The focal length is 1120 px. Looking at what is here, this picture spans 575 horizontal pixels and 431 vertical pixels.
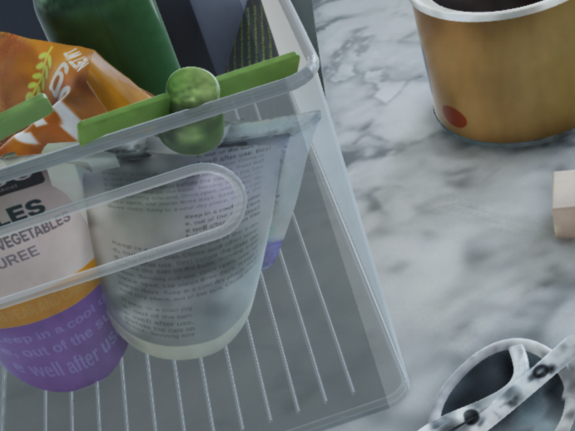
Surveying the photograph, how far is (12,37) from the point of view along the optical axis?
0.454 m

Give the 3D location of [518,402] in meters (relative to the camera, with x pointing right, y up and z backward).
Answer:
(0.070, -0.056, -0.332)

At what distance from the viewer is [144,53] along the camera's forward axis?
46.8 centimetres

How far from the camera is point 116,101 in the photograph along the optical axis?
41.8cm

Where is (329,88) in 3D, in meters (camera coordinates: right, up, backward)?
(0.021, 0.062, -0.553)

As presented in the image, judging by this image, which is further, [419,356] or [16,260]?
[419,356]

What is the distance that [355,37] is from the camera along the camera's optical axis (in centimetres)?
58.9

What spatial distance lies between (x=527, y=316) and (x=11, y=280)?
0.174 m

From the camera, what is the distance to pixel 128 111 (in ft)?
0.972

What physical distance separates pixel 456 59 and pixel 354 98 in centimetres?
9.0

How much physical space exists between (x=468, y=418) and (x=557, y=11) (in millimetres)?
182

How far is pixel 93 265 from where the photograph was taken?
376mm

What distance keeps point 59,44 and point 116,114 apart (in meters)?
0.150

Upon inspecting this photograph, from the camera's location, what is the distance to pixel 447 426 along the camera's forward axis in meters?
0.330

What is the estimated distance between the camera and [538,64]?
0.446 m
